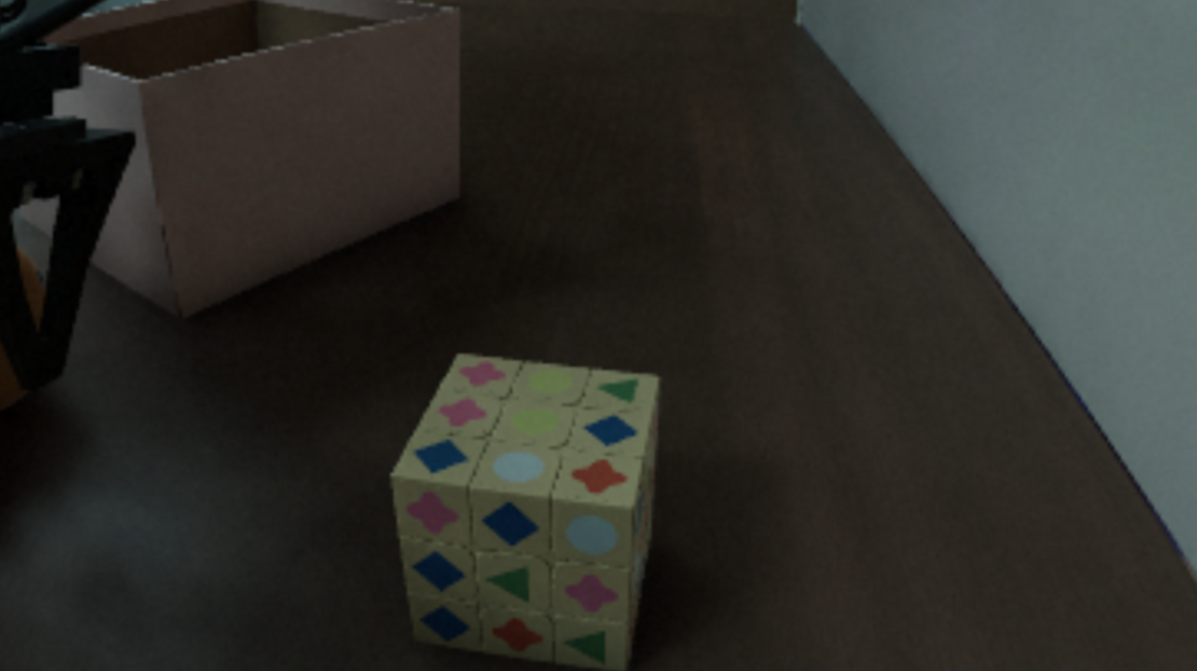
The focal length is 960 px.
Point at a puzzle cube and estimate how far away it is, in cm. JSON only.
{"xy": [484, 563], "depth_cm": 21.4}
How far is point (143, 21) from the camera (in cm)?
47.9
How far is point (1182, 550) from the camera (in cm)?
27.6
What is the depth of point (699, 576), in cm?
26.1
